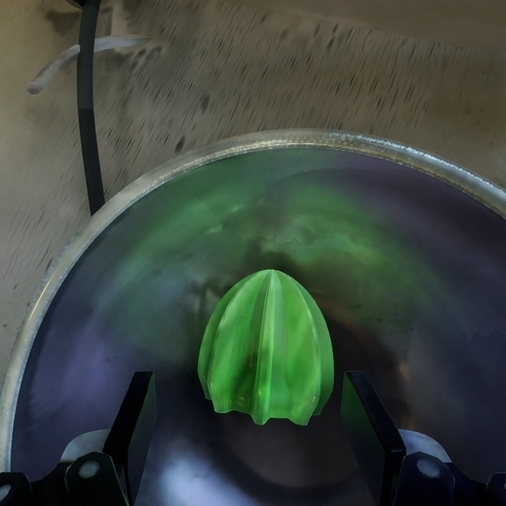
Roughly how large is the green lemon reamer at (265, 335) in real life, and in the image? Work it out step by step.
Actual span: about 5.9 cm
Endpoints: (264, 423), (267, 269)
Apparent span = sqrt((267 - 264)^2 + (423 - 269)^2) = 154 px
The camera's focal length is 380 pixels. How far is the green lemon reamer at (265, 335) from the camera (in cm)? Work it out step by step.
Distance from the camera = focal length * actual span / apparent span = 380 * 5.9 / 154 = 14.6 cm
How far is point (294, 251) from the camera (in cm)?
18.3
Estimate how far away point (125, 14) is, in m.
0.27
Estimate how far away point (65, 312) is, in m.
0.15
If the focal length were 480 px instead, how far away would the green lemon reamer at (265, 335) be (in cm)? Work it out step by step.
Distance from the camera = focal length * actual span / apparent span = 480 * 5.9 / 154 = 18.4 cm
